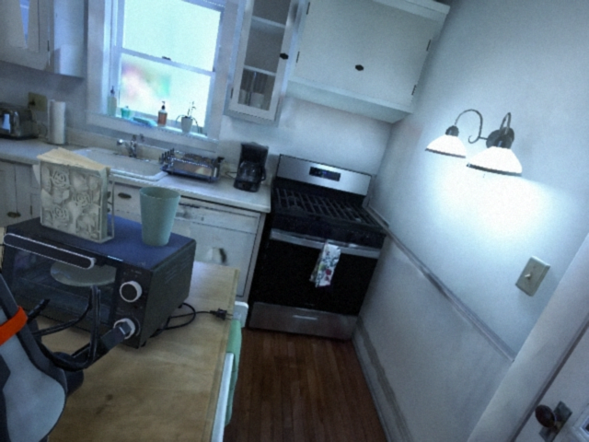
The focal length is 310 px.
Question: What's the as-the-crow-flies distance from point x=491, y=406 to the coffee maker at x=254, y=151? Use a full sentence.
Answer: A string stretched from point x=491, y=406 to the coffee maker at x=254, y=151 would measure 1.84 meters.

Question: From this vantage point, how far off is point x=235, y=243? Use a full sentence.
Answer: Along the camera's viewing axis, point x=235, y=243 is 2.06 meters out.

Question: Quick one: the coffee carafe at x=245, y=173 or the power cord at x=220, y=315, which is farther out from the camera? Use a full sentence.
Answer: From the camera's viewpoint, the farther of the power cord at x=220, y=315 and the coffee carafe at x=245, y=173 is the coffee carafe.

Question: The dish rack at x=188, y=167 is how far from the napkin holder at x=77, y=203? Use a full sentence.
Answer: A string stretched from the napkin holder at x=77, y=203 to the dish rack at x=188, y=167 would measure 1.47 meters.

Question: What margin of depth does the dish rack at x=188, y=167 have over the napkin holder at x=77, y=203? Use a full sentence.
Answer: The difference in camera distance, the dish rack at x=188, y=167 minus the napkin holder at x=77, y=203, is 1.41 meters.

Question: Does the coffee maker at x=254, y=151 fall at a range of less than 1 meter from the camera? (yes/no)
Answer: no

